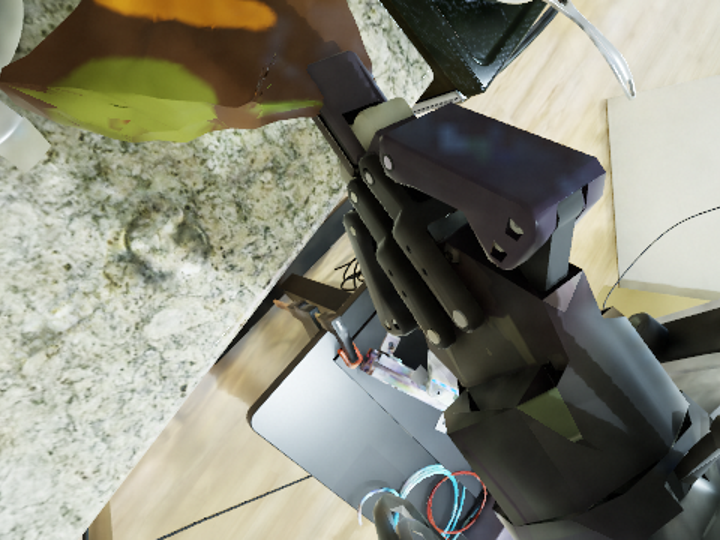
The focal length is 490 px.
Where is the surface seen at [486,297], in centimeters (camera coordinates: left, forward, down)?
(-3.8, 14.5, 0.8)

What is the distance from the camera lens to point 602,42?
0.69 metres

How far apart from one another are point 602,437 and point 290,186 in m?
0.55

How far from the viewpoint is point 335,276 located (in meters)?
1.70

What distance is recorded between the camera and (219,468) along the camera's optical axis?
158.0 cm

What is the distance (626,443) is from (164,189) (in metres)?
0.54

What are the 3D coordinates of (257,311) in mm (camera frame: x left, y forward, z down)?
(298, 1473, 121)

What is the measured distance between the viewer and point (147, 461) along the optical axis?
4.854 feet

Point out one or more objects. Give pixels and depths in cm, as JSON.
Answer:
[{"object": "black frying pan", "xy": [624, 74], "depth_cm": 70.5}]

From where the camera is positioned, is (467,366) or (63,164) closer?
(467,366)

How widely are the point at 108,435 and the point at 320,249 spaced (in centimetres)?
101.9

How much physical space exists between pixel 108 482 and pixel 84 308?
0.648 feet

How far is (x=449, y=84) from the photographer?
72.5 centimetres

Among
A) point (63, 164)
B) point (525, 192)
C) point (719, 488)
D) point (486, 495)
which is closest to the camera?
point (525, 192)

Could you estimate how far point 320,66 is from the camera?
17.2 centimetres

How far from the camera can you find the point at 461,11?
2.173 feet

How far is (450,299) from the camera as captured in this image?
14.9cm
